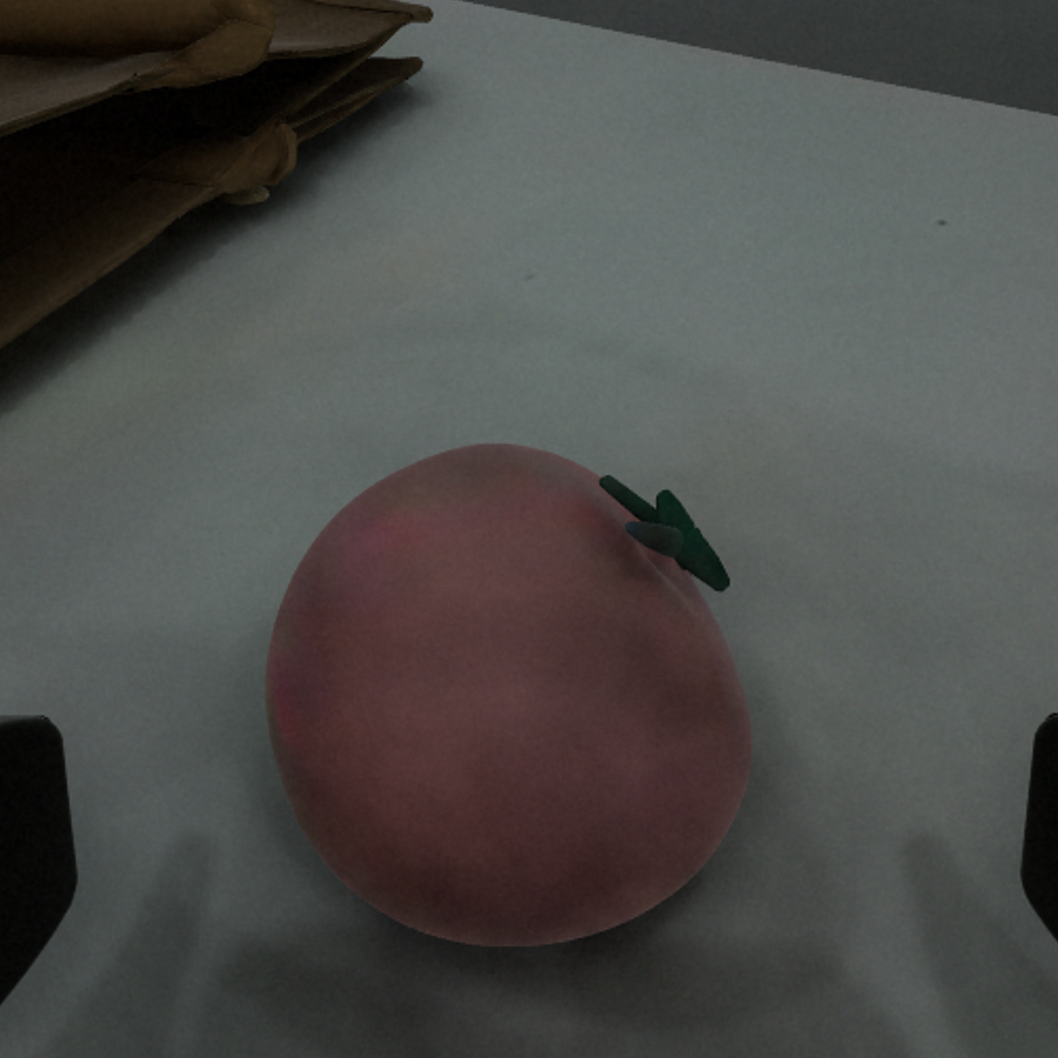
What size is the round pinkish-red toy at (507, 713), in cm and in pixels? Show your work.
True span ≈ 5.6 cm
Opposite edges: (467, 445), (542, 944)
Span in the image = √((542 − 467)² + (944 − 445)²) = 505 px
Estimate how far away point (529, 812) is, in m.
0.070
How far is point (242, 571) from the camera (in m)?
0.142
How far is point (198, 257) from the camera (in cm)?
21.4
